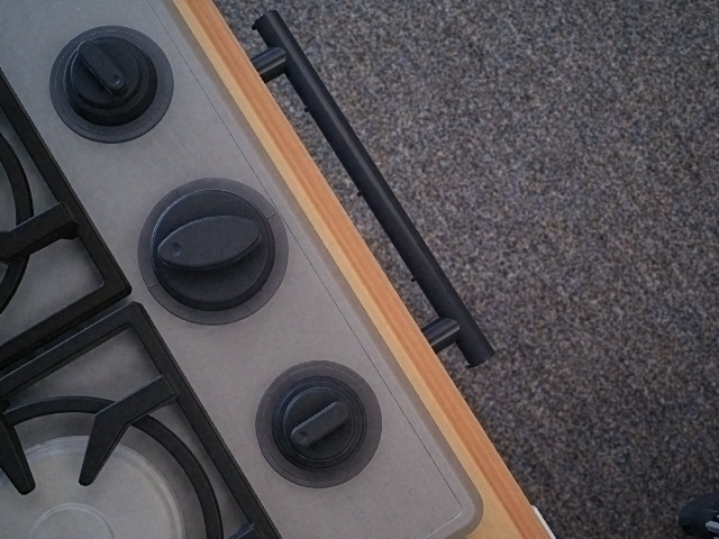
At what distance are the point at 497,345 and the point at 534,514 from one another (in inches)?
21.72

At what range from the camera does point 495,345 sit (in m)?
0.924

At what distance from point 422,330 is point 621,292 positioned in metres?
0.551

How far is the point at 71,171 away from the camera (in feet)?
1.215

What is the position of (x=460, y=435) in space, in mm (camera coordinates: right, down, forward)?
(41, 67, 379)

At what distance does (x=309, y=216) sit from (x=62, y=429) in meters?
0.128

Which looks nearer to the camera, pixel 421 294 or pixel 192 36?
pixel 192 36

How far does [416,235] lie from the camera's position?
447 mm

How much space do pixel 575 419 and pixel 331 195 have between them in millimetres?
602

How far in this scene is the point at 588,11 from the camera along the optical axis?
982 mm

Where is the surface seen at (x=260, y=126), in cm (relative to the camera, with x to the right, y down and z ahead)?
(-4.2, -6.0, 39.1)

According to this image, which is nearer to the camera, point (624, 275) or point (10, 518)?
point (10, 518)

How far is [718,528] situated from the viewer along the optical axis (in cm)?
81.2

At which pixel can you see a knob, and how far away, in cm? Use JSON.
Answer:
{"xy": [124, 85], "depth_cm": 35.5}

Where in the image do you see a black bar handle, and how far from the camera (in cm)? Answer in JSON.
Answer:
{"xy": [424, 266], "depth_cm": 44.4}

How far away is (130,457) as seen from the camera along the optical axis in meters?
0.354

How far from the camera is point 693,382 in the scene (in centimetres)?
93.3

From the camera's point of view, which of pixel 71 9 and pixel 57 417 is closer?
pixel 57 417

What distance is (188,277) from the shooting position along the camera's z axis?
35.6 centimetres
